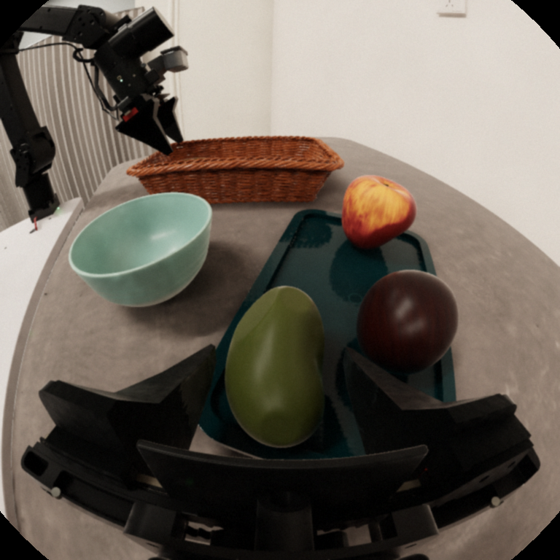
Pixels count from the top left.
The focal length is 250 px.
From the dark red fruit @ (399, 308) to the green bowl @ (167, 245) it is 21.0 centimetres.
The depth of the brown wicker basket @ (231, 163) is 26.6 centimetres.
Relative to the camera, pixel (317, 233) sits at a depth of 27.0 centimetres.
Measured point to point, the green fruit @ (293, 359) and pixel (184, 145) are 45.4 centimetres apart.
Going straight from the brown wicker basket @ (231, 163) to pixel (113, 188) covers 31.7 centimetres.
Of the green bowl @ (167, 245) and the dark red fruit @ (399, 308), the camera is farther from the green bowl.
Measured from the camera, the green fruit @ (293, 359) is 9.8 centimetres away.
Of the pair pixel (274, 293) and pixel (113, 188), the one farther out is pixel (113, 188).
